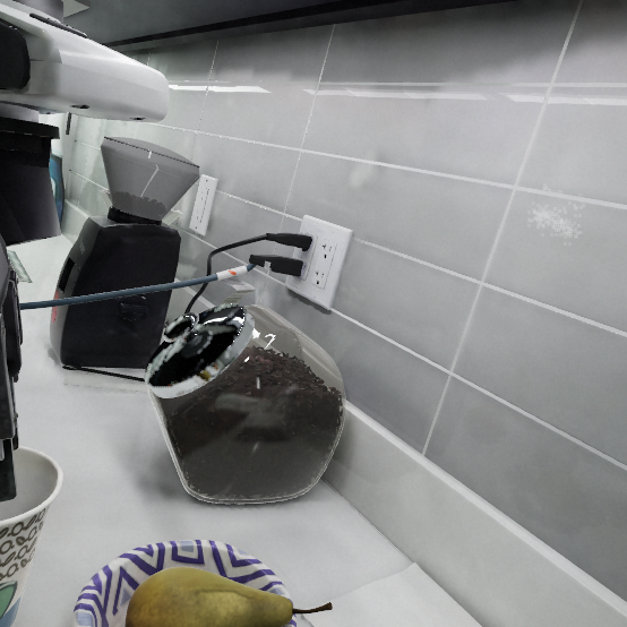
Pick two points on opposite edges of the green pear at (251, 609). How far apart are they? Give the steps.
Actual size: about 13.5 cm
Opposite edges: (126, 609), (331, 609)
Apparent size = 331 - 126 = 205 px
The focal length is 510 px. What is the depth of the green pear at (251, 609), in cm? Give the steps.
Depth = focal length * actual size / apparent size = 510 * 13.5 / 205 = 33.6 cm
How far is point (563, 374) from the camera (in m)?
0.471
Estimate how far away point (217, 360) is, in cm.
50.2
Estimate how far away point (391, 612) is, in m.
0.470
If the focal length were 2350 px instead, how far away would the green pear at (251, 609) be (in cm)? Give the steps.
Depth = focal length * actual size / apparent size = 2350 * 13.5 / 205 = 154.8 cm
